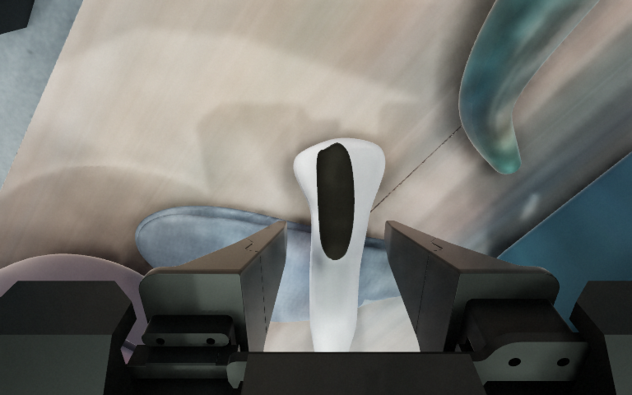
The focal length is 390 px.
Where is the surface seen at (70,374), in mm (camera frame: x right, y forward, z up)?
(-53, 84, -38)

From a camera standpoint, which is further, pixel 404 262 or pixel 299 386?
pixel 404 262

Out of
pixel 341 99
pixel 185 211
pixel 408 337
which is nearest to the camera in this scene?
pixel 341 99

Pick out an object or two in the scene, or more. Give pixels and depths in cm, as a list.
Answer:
- green toy chilli [534,34]: 12.6 cm

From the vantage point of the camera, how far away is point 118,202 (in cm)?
19.2

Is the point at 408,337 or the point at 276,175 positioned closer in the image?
the point at 276,175

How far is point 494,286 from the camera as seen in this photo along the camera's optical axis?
4.28 inches

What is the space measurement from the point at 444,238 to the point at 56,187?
0.195m

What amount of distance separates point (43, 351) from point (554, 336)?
0.118 metres

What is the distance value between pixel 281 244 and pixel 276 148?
0.045 meters

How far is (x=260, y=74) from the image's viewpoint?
159 mm

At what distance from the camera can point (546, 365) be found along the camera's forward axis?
0.097 m

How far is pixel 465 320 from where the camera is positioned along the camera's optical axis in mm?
112

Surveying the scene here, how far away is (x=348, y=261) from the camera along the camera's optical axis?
183mm

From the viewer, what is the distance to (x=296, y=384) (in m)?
0.078

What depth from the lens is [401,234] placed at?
0.501ft

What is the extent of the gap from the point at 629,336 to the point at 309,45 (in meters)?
0.133

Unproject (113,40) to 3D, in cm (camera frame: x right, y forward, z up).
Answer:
(-7.9, 15.2, 6.1)
